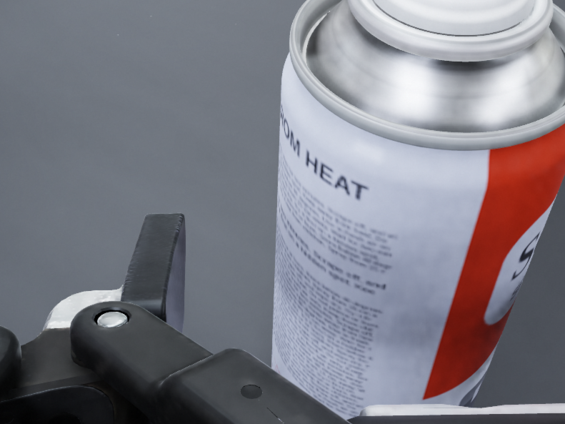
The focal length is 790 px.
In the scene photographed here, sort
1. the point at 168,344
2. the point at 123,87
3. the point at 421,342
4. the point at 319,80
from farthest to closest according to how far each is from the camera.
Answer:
the point at 123,87 → the point at 421,342 → the point at 319,80 → the point at 168,344

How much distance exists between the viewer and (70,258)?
28.2 cm

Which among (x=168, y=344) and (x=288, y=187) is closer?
(x=168, y=344)

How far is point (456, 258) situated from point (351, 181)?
2.3cm

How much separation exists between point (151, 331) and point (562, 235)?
22.3cm

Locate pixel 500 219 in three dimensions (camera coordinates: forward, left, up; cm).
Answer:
(12.9, -3.5, -0.1)

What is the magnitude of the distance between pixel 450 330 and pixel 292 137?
0.048 metres

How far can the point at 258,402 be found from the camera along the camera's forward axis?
9.0 cm

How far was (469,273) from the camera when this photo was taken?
0.450ft

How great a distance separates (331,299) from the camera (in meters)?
0.150

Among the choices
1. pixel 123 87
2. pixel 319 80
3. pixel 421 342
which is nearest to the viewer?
pixel 319 80

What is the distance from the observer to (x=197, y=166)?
31.7 centimetres

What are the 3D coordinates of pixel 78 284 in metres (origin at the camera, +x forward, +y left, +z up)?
(0.274, 0.072, -0.025)

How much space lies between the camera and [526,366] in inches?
10.10

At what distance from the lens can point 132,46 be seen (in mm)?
374

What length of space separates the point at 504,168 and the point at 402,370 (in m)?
0.054

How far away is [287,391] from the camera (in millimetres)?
92

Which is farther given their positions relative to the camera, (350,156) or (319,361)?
(319,361)

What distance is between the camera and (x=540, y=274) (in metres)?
0.283

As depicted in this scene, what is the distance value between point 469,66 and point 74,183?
0.219 metres

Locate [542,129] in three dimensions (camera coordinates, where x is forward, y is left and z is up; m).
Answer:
(0.118, -0.039, 0.012)
